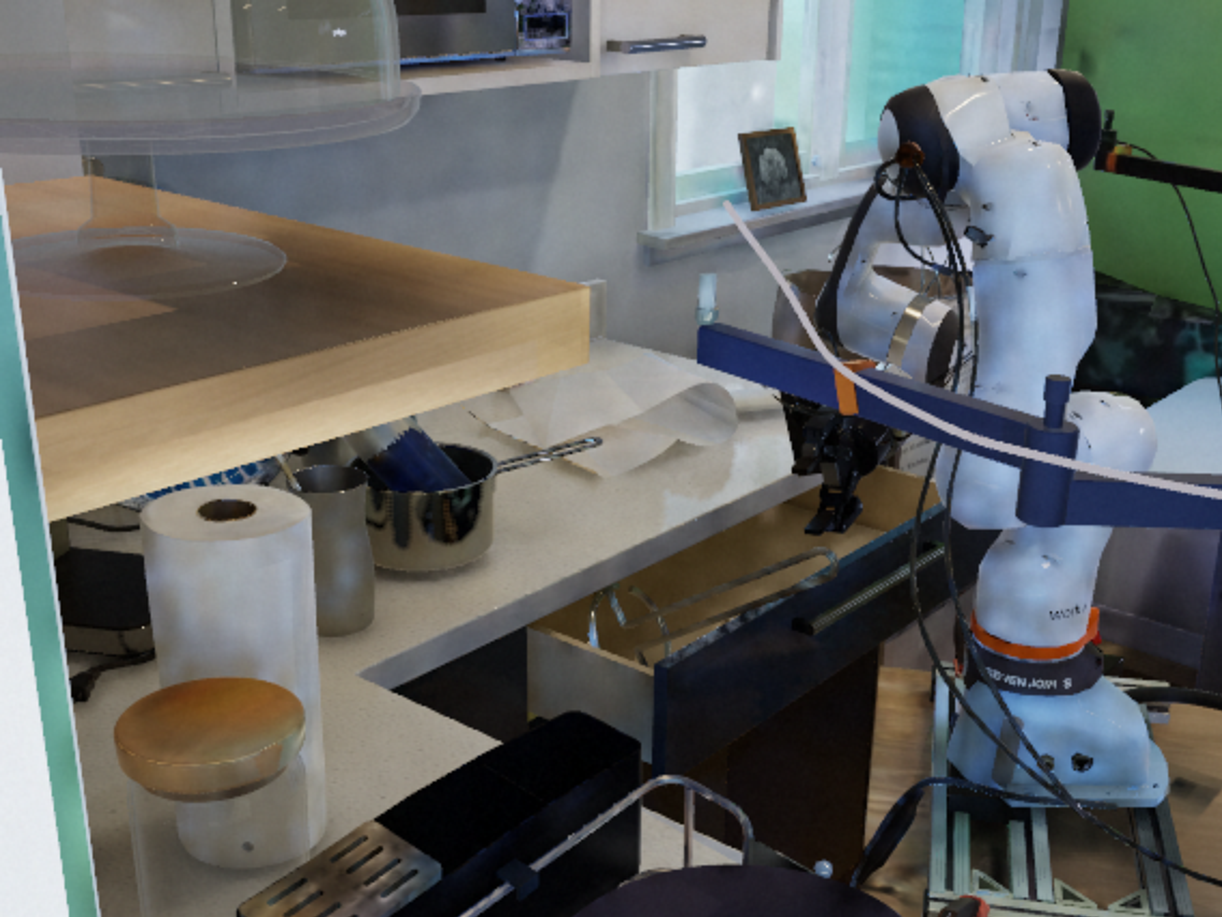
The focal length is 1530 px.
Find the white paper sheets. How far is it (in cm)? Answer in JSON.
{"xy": [575, 410], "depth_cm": 220.9}
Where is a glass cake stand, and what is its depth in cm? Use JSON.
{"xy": [123, 261], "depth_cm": 70.8}
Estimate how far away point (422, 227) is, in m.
2.307
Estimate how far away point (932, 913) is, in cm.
138.8
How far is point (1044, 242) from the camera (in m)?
1.389
